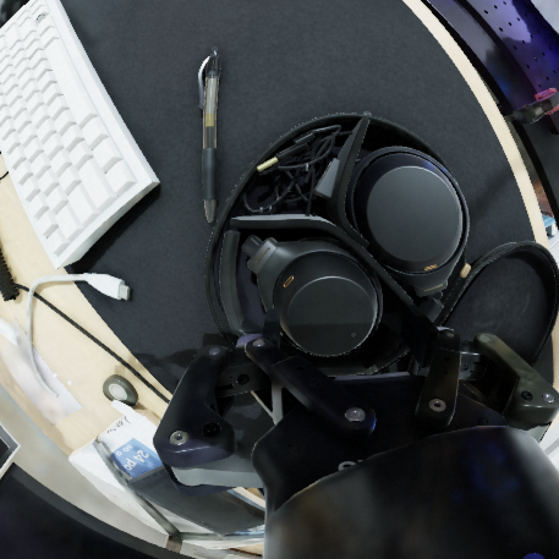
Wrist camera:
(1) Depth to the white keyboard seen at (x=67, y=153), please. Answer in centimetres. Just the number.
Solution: 16.9
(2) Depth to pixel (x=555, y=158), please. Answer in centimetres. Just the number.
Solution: 19.9
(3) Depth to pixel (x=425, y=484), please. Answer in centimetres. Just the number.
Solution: 3.0
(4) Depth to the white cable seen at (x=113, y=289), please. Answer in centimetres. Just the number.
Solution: 21.8
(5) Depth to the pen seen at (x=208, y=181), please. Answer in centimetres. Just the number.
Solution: 19.1
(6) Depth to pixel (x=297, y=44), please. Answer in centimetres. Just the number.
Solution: 16.6
